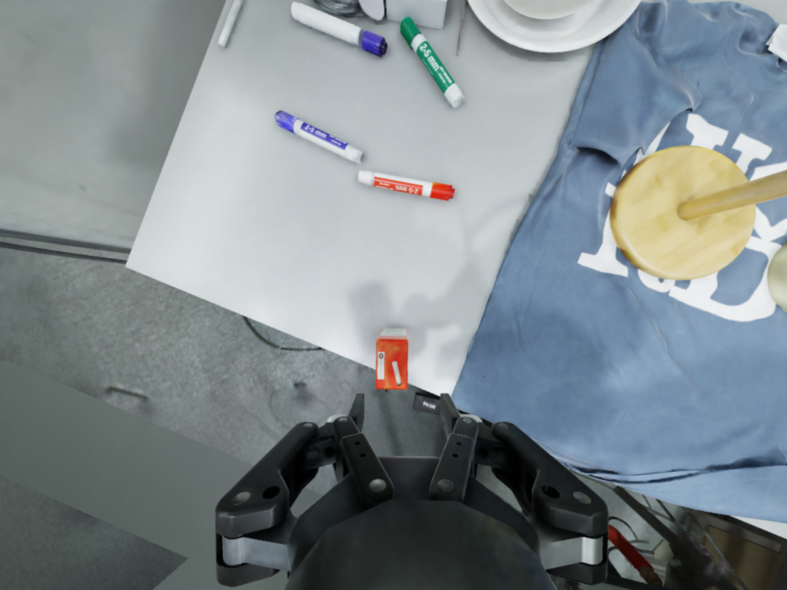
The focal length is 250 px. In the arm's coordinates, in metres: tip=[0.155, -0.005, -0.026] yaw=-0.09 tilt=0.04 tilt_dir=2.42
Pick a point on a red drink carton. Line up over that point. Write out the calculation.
Red drink carton: pixel (395, 347)
Spot straight below the gripper: (402, 380)
Gap right in the image ≈ -0.007 m
Gap up in the image ≈ 0.032 m
Image right, in the arm's axes = (cos(yaw), sin(yaw)) = (cos(-0.09), sin(-0.09)) = (0.996, -0.090)
Image up, in the arm's axes = (-sin(yaw), cos(yaw)) = (0.090, 0.996)
Move = gap right * image right + gap up * image up = -0.007 * (0.996, -0.090) + 0.032 * (0.090, 0.996) = (-0.004, 0.033) m
Target = tip + move = (0.155, -0.005) + (-0.004, 0.033) = (0.151, 0.028) m
Distance to move = sqrt((-0.004)^2 + 0.033^2) = 0.033 m
Lined up before moving (within 0.02 m)? 0.033 >= 0.02, so no
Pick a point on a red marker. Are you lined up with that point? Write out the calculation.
Red marker: pixel (410, 188)
Spot straight below the gripper: (402, 380)
Gap right in the image ≈ 0.012 m
Gap up in the image ≈ 0.216 m
Image right, in the arm's axes = (cos(yaw), sin(yaw)) = (cos(-0.09), sin(-0.09)) = (0.996, -0.090)
Image up, in the arm's axes = (-sin(yaw), cos(yaw)) = (0.090, 0.996)
Move = gap right * image right + gap up * image up = 0.012 * (0.996, -0.090) + 0.216 * (0.090, 0.996) = (0.031, 0.214) m
Target = tip + move = (0.155, -0.005) + (0.031, 0.214) = (0.186, 0.209) m
Distance to move = sqrt(0.031^2 + 0.214^2) = 0.216 m
Lined up (within 0.02 m)? 0.216 >= 0.02, so no
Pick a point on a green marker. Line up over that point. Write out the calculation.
Green marker: pixel (443, 80)
Spot straight below the gripper: (402, 380)
Gap right in the image ≈ 0.052 m
Gap up in the image ≈ 0.350 m
Image right, in the arm's axes = (cos(yaw), sin(yaw)) = (cos(-0.09), sin(-0.09)) = (0.996, -0.090)
Image up, in the arm's axes = (-sin(yaw), cos(yaw)) = (0.090, 0.996)
Move = gap right * image right + gap up * image up = 0.052 * (0.996, -0.090) + 0.350 * (0.090, 0.996) = (0.083, 0.344) m
Target = tip + move = (0.155, -0.005) + (0.083, 0.344) = (0.238, 0.339) m
Distance to move = sqrt(0.083^2 + 0.344^2) = 0.354 m
Lined up before moving (within 0.02 m)? 0.354 >= 0.02, so no
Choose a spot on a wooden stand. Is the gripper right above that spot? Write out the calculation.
Wooden stand: pixel (663, 218)
Spot straight below the gripper: (402, 380)
Gap right in the image ≈ 0.319 m
Gap up in the image ≈ 0.175 m
Image right, in the arm's axes = (cos(yaw), sin(yaw)) = (cos(-0.09), sin(-0.09)) = (0.996, -0.090)
Image up, in the arm's axes = (-sin(yaw), cos(yaw)) = (0.090, 0.996)
Move = gap right * image right + gap up * image up = 0.319 * (0.996, -0.090) + 0.175 * (0.090, 0.996) = (0.333, 0.146) m
Target = tip + move = (0.155, -0.005) + (0.333, 0.146) = (0.488, 0.141) m
Distance to move = sqrt(0.333^2 + 0.146^2) = 0.364 m
Lined up (within 0.02 m)? 0.364 >= 0.02, so no
